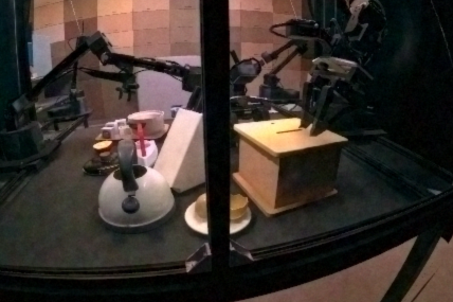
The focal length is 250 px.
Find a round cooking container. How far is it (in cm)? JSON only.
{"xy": [147, 123], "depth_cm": 71.1}
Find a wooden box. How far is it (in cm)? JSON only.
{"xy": [297, 173], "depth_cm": 36.9}
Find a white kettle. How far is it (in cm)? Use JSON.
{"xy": [137, 196], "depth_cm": 33.4}
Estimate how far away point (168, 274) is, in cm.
25.0
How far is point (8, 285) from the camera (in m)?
0.21
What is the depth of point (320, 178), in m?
0.39
